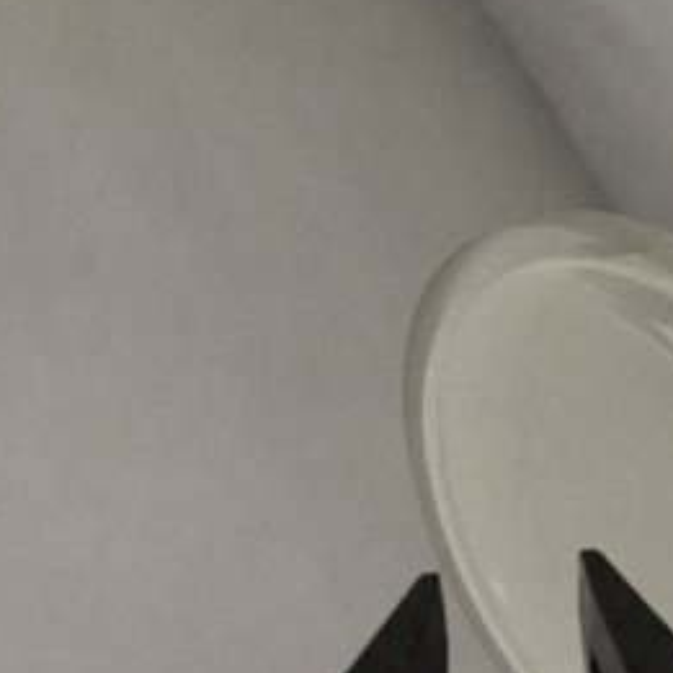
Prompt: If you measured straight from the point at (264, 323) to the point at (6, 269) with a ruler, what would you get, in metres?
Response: The point at (264, 323) and the point at (6, 269) sit about 0.096 metres from each other.

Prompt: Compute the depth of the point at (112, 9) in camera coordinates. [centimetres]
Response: Relative to the camera, the point at (112, 9) sits at a depth of 30.3 centimetres.

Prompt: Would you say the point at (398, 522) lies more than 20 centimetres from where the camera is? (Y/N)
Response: Y

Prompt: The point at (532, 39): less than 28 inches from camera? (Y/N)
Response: Y

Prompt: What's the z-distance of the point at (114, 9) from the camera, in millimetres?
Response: The depth of the point at (114, 9) is 303 millimetres.

